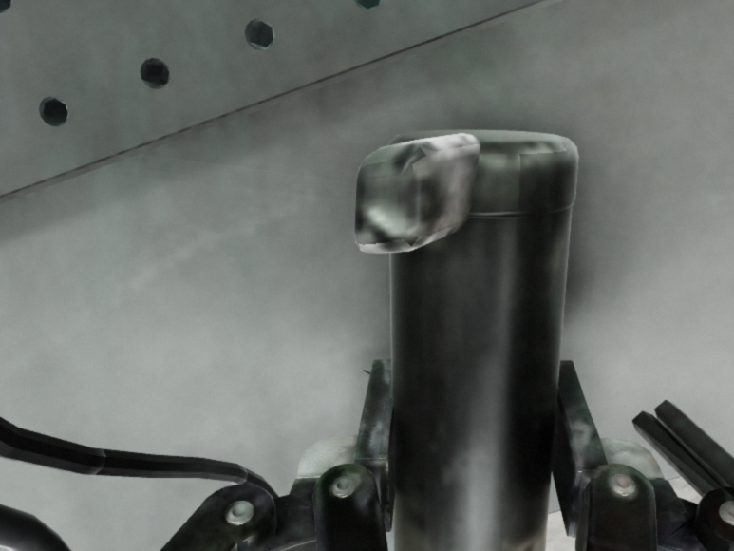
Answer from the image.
1. So how far away from us is point (x=446, y=486) in this picture? Round it.
Approximately 13 cm
2. How far apart are point (x=297, y=216) and point (x=446, y=486) in real space, point to point? Round it.
Approximately 8 cm
3. Measure the straight-line distance from point (x=645, y=16) to the black cylinder at (x=473, y=422). Round it.
Approximately 10 cm
4. Quick one: depth of point (x=34, y=281)? Round it.
Approximately 17 cm
5. does the black cylinder at (x=473, y=422) sit further than 7 cm away from the lens
Yes
